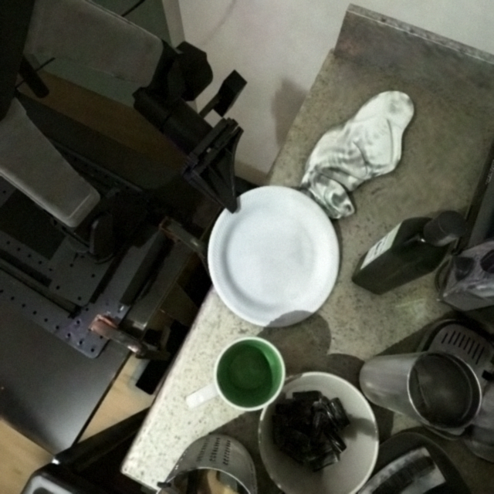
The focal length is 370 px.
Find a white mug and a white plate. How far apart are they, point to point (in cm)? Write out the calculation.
White mug: at (256, 376), depth ≈ 56.0 cm
White plate: at (279, 256), depth ≈ 59.6 cm
Gap in the image plane ≈ 18.5 cm
Depth gap = 59.6 − 56.0 = 3.6 cm
Total distance = √(gap in the image plane² + depth gap²) = √(18.5² + 3.6²) = 18.8 cm
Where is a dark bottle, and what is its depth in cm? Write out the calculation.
Position in the image: (387, 263)
Opposite edges: (383, 237), (417, 278)
Size in pixels = √((417 − 383)² + (278 − 237)²) = 53 px
Actual size ≈ 7.4 cm
Depth = focal length × actual size / size in pixels = 370 × 7.4 / 53 = 51.7 cm
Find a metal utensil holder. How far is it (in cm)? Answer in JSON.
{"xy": [245, 465], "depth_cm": 44.0}
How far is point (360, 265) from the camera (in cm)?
58.3
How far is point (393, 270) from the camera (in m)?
0.487
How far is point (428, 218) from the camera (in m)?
0.418
